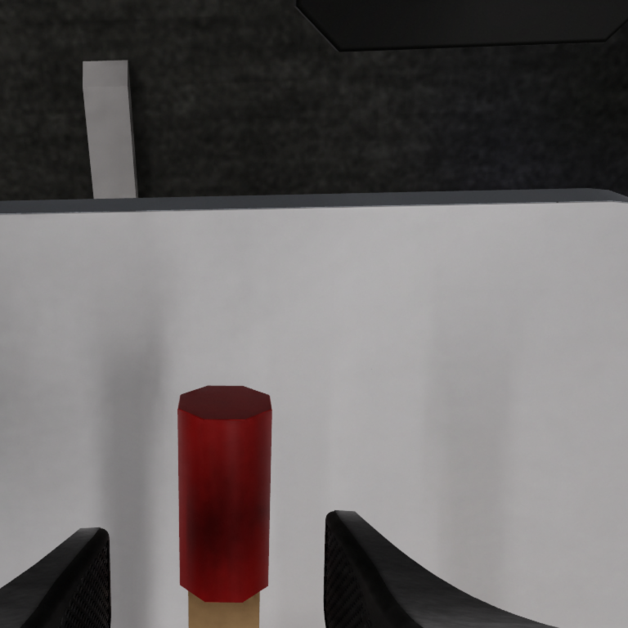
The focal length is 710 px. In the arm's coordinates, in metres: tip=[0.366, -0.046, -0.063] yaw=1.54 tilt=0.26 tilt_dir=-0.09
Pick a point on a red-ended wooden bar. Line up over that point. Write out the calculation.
Red-ended wooden bar: at (222, 438)
Going straight down, the gripper lands at: (217, 514)
Error right in the picture ≈ 0.001 m
Error up in the picture ≈ 0.019 m
Picture right, in the arm's axes = (cos(yaw), sin(yaw)) = (cos(1.54), sin(1.54)) = (0.031, 1.000)
Picture up, in the arm's axes = (-sin(yaw), cos(yaw)) = (-1.000, 0.031)
Move = error right · picture right + error up · picture up = 0.001 · (0.031, 1.000) + 0.019 · (-1.000, 0.031) = (-0.019, 0.002) m
Target = tip + move = (0.366, -0.046) + (-0.019, 0.002) = (0.347, -0.044) m
Length of the move = √((-0.019)² + 0.002²) = 0.019 m
Lined up before moving (within 0.02 m)? 0.019 < 0.02, so yes
